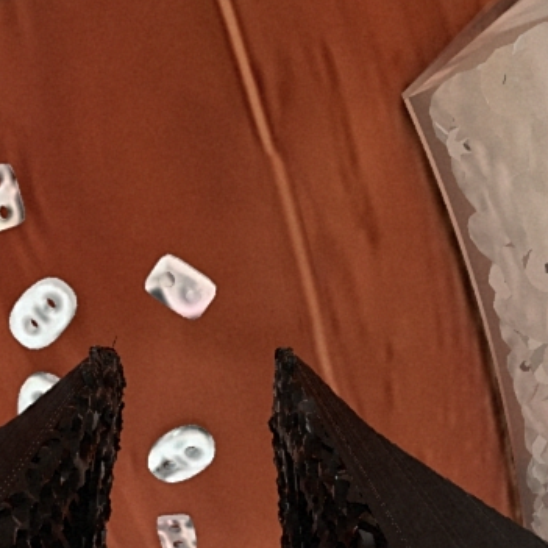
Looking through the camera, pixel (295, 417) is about 7 cm away.
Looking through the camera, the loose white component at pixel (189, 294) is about 13 cm away.
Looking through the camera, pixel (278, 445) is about 9 cm away.
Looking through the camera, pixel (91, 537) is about 7 cm away.
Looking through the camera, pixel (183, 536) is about 14 cm away.
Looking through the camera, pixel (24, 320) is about 12 cm away.
